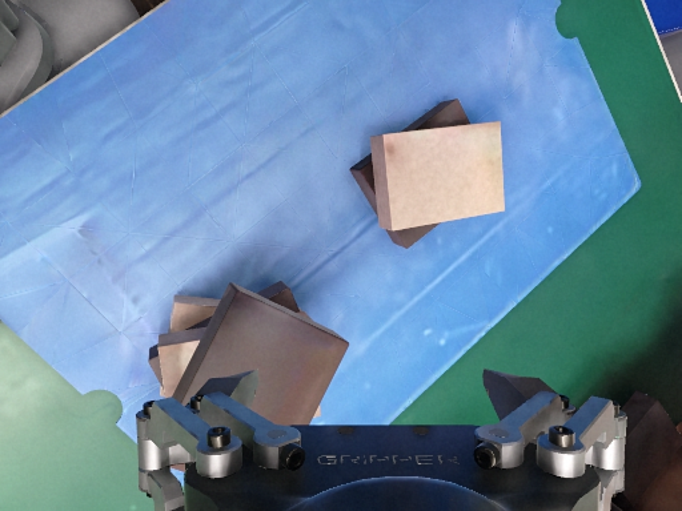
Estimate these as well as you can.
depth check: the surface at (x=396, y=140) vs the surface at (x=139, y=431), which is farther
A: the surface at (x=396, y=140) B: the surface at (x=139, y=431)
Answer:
A
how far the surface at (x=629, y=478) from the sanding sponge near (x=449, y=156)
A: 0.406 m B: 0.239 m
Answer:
A
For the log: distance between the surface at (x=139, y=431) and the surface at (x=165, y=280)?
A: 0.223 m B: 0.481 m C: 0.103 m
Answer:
A
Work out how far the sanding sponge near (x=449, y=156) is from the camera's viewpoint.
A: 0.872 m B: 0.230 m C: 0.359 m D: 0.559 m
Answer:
C
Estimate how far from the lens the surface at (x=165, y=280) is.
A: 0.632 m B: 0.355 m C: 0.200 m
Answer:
B
